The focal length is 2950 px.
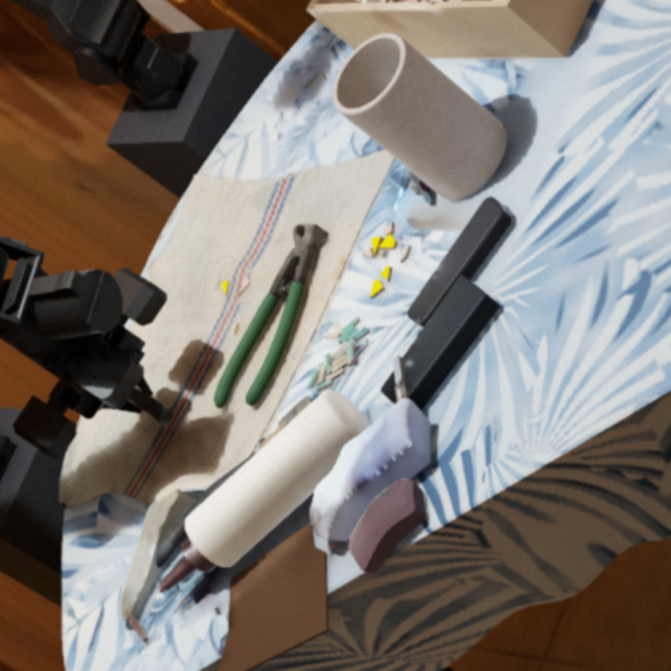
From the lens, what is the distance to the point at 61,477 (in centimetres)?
290.7

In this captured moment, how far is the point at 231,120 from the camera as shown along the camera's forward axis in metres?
3.119

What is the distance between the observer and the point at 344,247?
2.772m

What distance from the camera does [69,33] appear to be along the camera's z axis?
3.033 m

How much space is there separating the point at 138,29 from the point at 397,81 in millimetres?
586

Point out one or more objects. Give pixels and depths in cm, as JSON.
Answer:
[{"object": "brown board", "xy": [269, 614], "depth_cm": 257.3}, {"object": "black case", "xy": [431, 359], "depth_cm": 256.3}, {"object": "grey vase", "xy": [391, 80], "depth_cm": 267.9}, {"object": "reddish-brown curved block", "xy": [385, 524], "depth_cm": 249.1}]

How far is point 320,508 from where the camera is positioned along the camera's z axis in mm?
2548

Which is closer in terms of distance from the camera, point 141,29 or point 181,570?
point 181,570

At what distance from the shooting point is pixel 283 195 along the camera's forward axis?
2.888m

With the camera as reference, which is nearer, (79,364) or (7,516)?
(79,364)

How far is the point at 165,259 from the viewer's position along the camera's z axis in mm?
2963

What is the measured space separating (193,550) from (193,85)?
67.3cm

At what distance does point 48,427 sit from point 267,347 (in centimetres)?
22.1

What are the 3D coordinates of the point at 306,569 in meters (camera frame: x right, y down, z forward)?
(-0.025, 0.203, 2.568)

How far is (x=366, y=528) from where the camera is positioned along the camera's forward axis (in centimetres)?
250.2

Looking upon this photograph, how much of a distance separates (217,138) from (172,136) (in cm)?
4.8

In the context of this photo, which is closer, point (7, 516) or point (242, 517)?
point (242, 517)

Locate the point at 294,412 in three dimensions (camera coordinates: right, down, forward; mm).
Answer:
(-37, 70, 2671)
